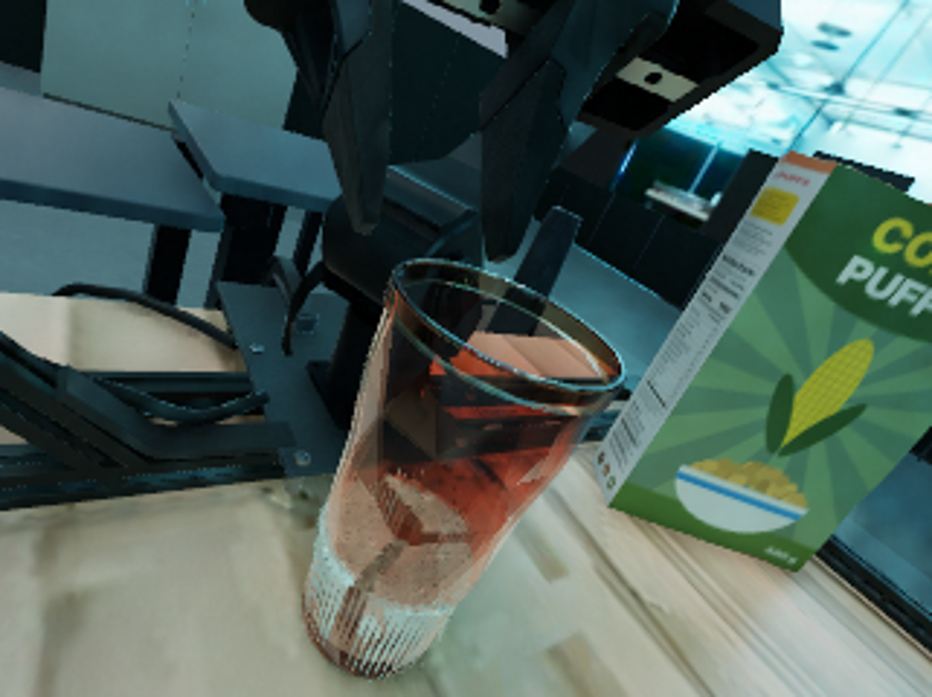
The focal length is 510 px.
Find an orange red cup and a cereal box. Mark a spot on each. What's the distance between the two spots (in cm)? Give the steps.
Orange red cup: pixel (448, 381), depth ≈ 14.6 cm
Cereal box: pixel (741, 448), depth ≈ 35.3 cm
Offset in the image plane ≈ 21.6 cm
Depth offset = 35.3 - 14.6 = 20.7 cm
Straight-line distance = √(offset in the image plane² + depth offset²) = √(21.6² + 20.7²) = 29.9 cm
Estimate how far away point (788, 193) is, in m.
0.306
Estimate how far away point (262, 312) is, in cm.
38.9
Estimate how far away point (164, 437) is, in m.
0.243
